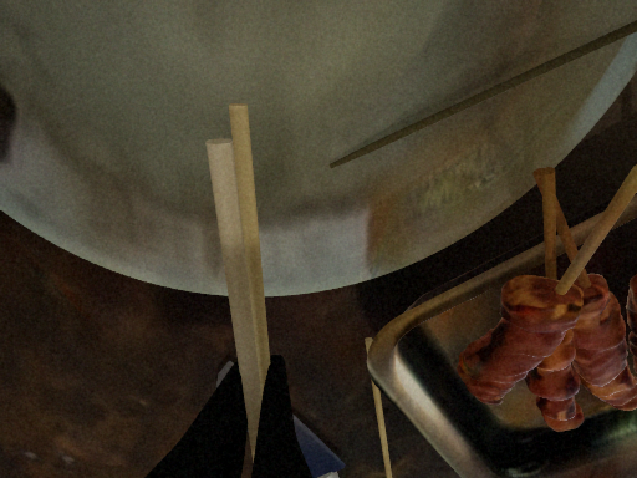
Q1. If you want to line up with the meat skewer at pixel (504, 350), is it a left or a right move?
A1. The lateral correction needed for the meat skewer at pixel (504, 350) is to the right.

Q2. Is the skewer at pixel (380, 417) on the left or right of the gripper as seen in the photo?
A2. With respect to the fingers, the skewer at pixel (380, 417) is located on the right.

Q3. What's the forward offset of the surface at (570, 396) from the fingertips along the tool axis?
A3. Moving straight along its axis, the tool tip reaches the level of the surface at (570, 396) after 6.5 cm.

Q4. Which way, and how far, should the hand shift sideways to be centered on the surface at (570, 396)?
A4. Measured sideways from the fingers, the position of the surface at (570, 396) is 16.9 cm right.

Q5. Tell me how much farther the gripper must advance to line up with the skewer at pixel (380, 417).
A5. Along the tool axis, the skewer at pixel (380, 417) sits beyond the tool tip by 8.7 cm.

